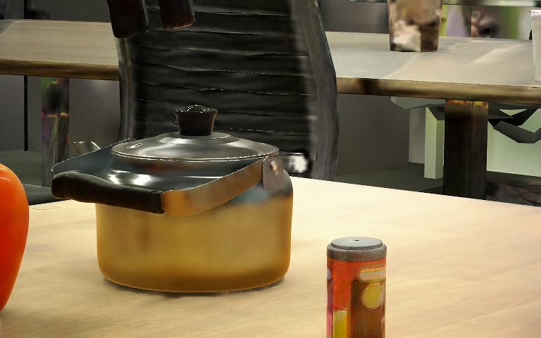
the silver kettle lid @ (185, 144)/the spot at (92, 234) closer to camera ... silver kettle lid @ (185, 144)
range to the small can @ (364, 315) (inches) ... 32.1
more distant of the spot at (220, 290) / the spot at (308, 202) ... spot at (308, 202)
